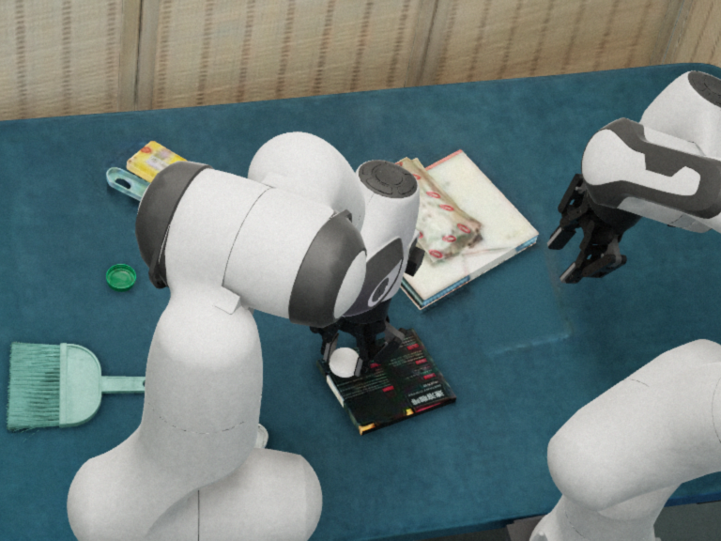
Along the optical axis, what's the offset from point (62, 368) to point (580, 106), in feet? about 1.2 feet
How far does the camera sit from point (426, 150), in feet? about 8.7 feet
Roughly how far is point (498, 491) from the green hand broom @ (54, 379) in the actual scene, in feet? about 1.9 feet
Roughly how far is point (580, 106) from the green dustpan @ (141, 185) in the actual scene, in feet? about 2.2 feet
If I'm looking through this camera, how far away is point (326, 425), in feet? about 7.8 feet
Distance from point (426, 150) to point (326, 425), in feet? about 1.6 feet
